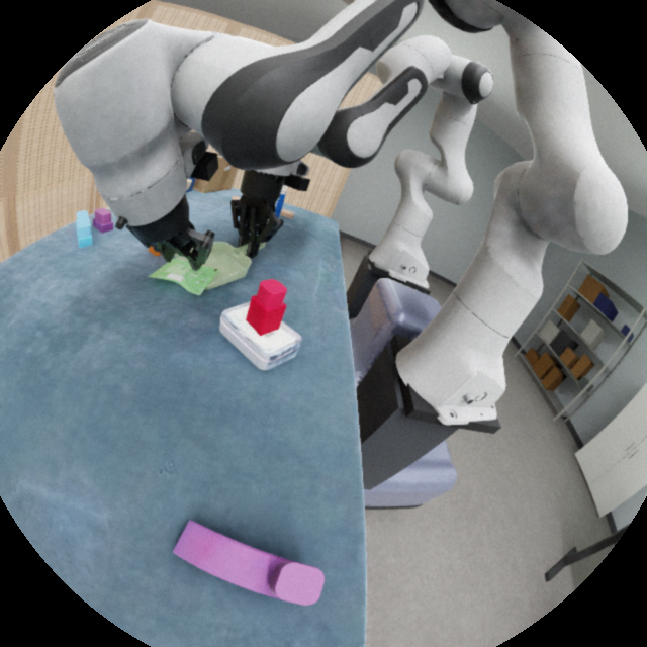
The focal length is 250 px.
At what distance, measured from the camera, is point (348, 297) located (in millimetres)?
886

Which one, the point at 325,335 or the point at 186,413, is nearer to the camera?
the point at 186,413

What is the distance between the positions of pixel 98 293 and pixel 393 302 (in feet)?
1.82

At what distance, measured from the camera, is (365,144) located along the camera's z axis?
29.5 centimetres

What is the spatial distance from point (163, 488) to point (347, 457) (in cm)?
18.1

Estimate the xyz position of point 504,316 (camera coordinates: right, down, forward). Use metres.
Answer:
(0.221, -0.008, 0.253)

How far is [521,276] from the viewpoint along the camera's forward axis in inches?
9.01

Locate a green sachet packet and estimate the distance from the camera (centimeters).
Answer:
[184, 270], 37.0 centimeters

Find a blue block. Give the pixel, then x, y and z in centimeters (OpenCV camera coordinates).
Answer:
(86, 235), at (-45.8, -17.1, 31.3)

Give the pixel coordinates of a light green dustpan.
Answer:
(234, 264)

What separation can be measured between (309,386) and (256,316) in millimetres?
106

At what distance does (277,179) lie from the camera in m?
0.38

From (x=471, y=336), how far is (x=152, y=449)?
369 mm

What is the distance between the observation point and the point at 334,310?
18.25 inches

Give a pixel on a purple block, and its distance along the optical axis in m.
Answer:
(200, 544), 0.108 m

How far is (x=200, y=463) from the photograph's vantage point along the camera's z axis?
17.8 cm

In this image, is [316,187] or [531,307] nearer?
[531,307]

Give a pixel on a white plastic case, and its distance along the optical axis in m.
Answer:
(287, 344), 0.301 m

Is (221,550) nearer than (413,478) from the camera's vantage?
Yes

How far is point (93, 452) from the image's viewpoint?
0.435 ft

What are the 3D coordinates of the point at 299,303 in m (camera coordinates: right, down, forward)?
(-0.041, -0.034, 0.439)

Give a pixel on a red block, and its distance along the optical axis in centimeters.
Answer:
(270, 294), 26.9 centimeters

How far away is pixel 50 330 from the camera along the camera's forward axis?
0.18 metres
